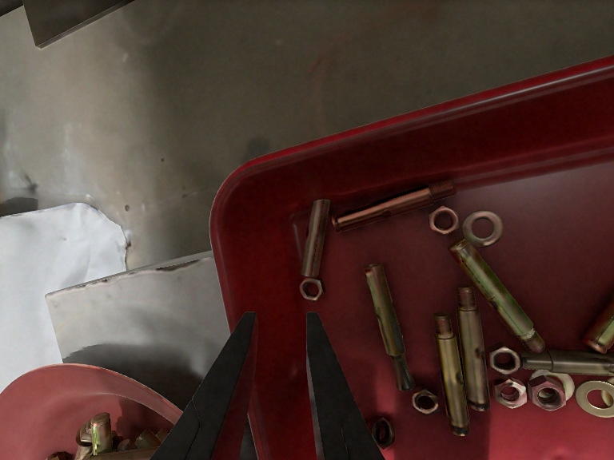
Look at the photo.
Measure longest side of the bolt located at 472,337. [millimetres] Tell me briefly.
56 mm end to end.
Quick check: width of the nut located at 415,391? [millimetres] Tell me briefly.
Roughly 12 mm.
